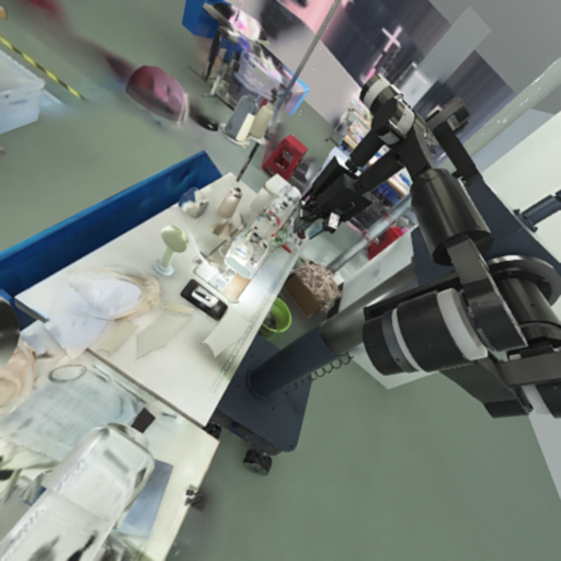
I'd like to know the distance between the white fabric panel at (149, 335) and pixel (31, 292). Write numbers in words.

twenty-eight centimetres

I'd like to know the distance between the white sewing machine at (273, 209) and pixel (191, 230). Write numbers in words.

thirty-three centimetres

I'd like to know the distance between pixel (365, 178) and pixel (80, 231). Write numbers in words.

eighty-eight centimetres

